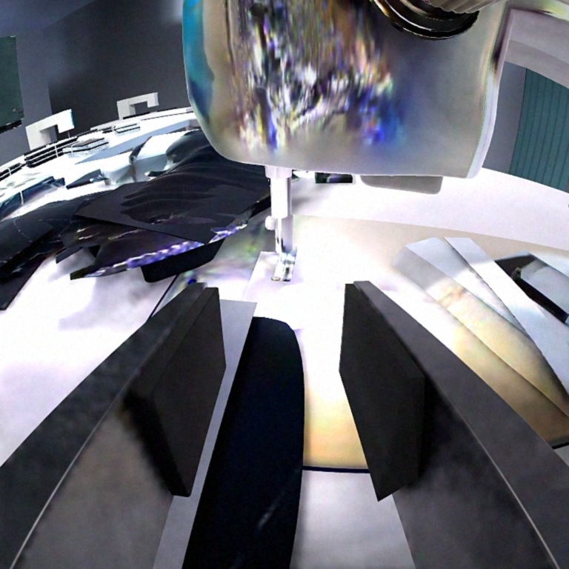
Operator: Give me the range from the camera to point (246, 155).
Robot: Around 8.9 cm.
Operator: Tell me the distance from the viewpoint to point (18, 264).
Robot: Around 16.1 cm.
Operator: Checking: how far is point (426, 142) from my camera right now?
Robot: Around 7.1 cm.
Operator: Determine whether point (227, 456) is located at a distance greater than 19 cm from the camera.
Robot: No.
